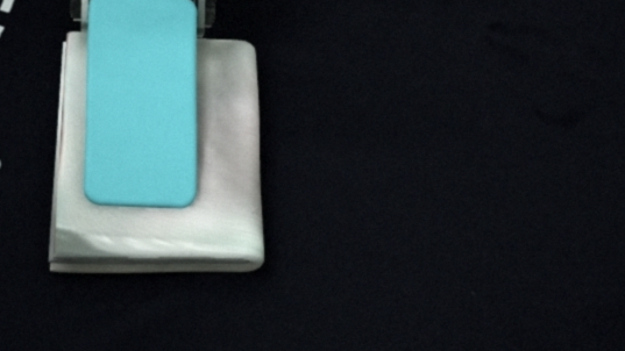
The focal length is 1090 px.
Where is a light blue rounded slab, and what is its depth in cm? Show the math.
Pixel: (129, 92)
Edges: (86, 98), (196, 98)
Apparent size = 196 - 86 = 110 px
True size ≈ 7.0 cm
Depth = focal length · true size / apparent size = 1090 · 7.0 / 110 = 69.4 cm
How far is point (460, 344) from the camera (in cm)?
70.0
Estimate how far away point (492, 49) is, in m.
0.833
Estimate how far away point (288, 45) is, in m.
0.805
